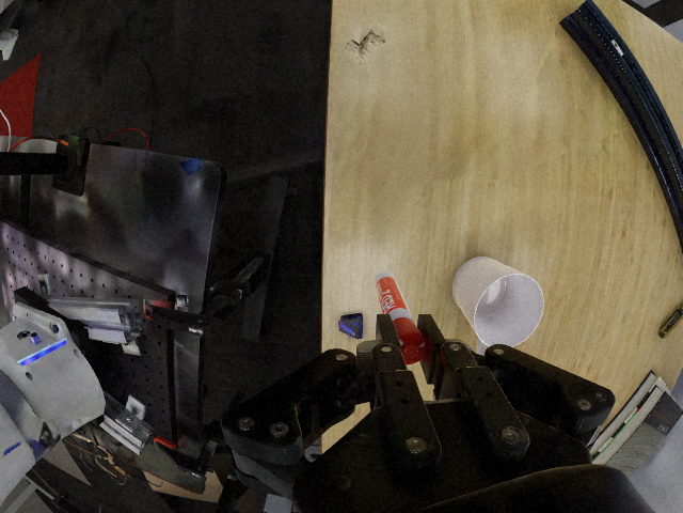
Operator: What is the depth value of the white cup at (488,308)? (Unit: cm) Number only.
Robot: 31.4
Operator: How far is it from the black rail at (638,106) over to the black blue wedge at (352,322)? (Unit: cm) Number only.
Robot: 45.6
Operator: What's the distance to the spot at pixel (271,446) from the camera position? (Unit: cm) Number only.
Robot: 6.8
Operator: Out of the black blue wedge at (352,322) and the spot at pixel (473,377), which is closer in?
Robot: spot at pixel (473,377)
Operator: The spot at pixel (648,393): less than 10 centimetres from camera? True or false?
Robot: False.
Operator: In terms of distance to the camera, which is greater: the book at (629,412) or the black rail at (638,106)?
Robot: book
